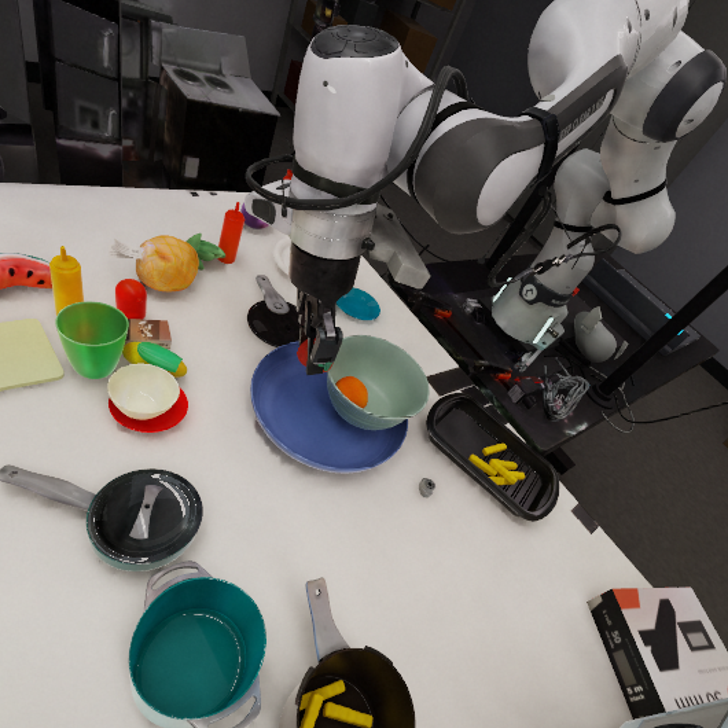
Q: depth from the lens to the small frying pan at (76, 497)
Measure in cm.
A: It's 50.7 cm away.
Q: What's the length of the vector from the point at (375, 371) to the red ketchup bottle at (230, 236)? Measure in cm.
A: Close to 36.4 cm.
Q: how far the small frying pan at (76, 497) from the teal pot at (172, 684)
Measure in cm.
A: Straight line: 21.5 cm.
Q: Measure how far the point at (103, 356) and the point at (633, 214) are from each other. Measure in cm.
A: It's about 89.5 cm.
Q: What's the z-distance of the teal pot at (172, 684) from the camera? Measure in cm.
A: Depth: 44.0 cm.
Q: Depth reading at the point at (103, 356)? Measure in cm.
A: Roughly 60.6 cm.
